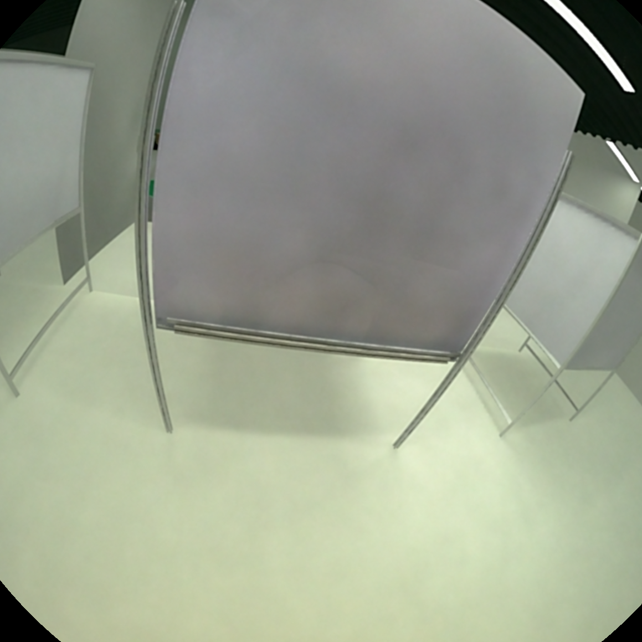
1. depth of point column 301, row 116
Somewhere near 0.580 meters.
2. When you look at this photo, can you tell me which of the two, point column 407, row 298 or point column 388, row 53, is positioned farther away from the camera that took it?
Point column 407, row 298 is farther.
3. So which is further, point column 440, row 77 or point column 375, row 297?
Point column 375, row 297.
